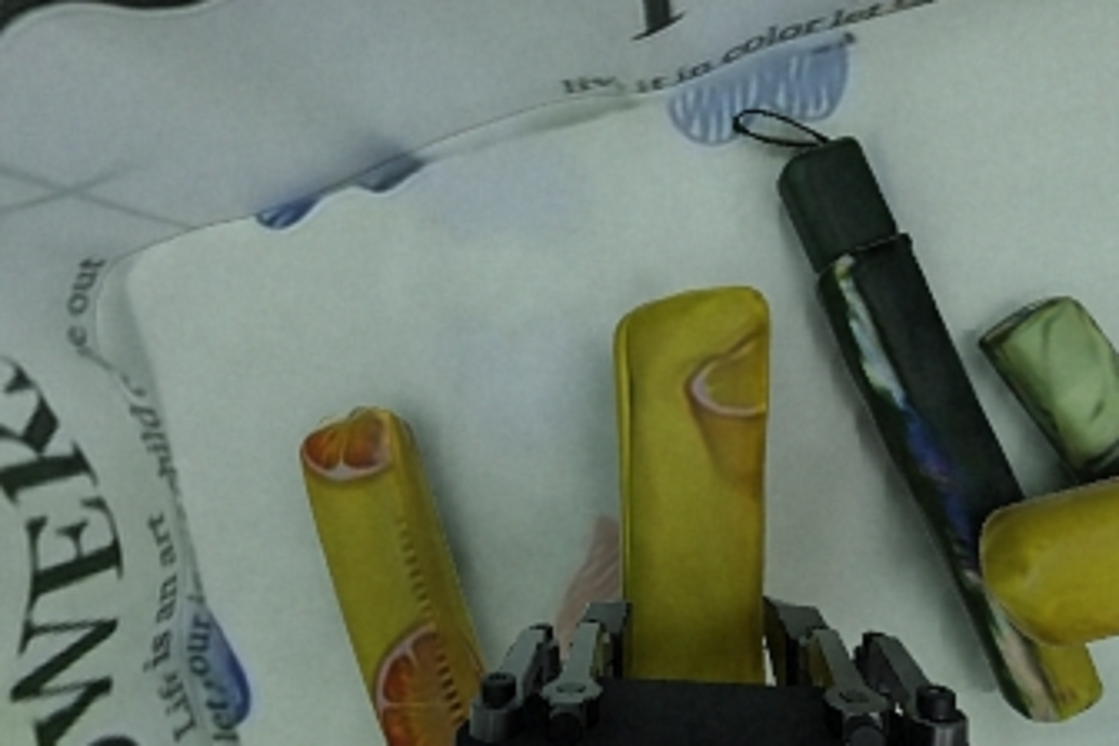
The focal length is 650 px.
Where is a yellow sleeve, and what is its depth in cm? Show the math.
Location: (691, 614)
Edge pixels: (620, 484), (765, 484)
Apparent size = 765 − 620 = 145 px
Physical size ≈ 4.5 cm
Depth = focal length × physical size ÷ apparent size = 650 × 4.5 ÷ 145 = 20.2 cm
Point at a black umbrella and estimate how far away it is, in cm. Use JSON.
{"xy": [830, 208], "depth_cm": 26.8}
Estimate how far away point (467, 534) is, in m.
0.311
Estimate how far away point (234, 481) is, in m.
0.317
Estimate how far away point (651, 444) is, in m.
0.201
